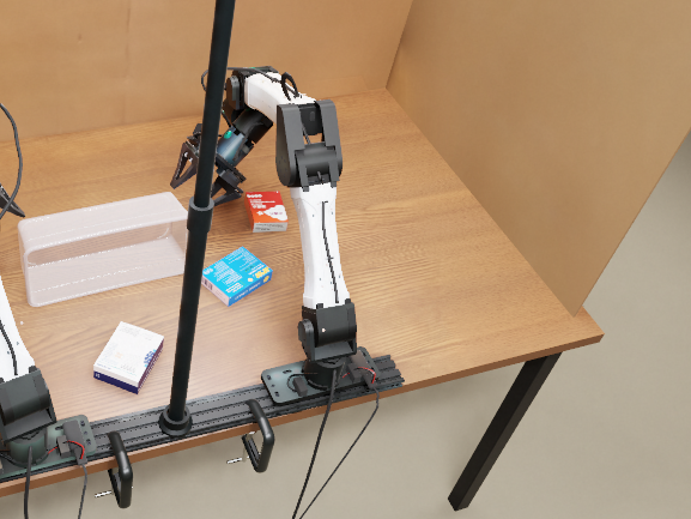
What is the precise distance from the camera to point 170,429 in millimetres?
1426

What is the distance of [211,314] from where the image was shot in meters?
1.648

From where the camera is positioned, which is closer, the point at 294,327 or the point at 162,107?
the point at 294,327

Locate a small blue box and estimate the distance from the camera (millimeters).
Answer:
(242, 269), 1709 millimeters

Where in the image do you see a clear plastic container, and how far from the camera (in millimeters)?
(76, 253), 1665 millimeters

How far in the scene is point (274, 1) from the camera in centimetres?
192.1

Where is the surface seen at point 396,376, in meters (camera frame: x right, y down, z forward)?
(0.088, 0.205, 1.620)

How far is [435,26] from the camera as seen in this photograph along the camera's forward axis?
2.051 metres

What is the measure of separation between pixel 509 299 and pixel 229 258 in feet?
1.817

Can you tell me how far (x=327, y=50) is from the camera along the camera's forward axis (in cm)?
208.8

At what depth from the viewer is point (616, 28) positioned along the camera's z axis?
161.9cm

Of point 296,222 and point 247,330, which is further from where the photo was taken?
point 296,222

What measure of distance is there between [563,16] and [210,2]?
67.8cm

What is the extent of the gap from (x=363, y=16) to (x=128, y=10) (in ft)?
1.795

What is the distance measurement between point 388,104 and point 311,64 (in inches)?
9.03

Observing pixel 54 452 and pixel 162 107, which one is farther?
pixel 162 107

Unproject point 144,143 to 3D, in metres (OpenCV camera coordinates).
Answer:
(-0.431, -0.249, 1.943)

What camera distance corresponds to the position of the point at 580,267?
70.73 inches

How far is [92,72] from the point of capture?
1.837 metres
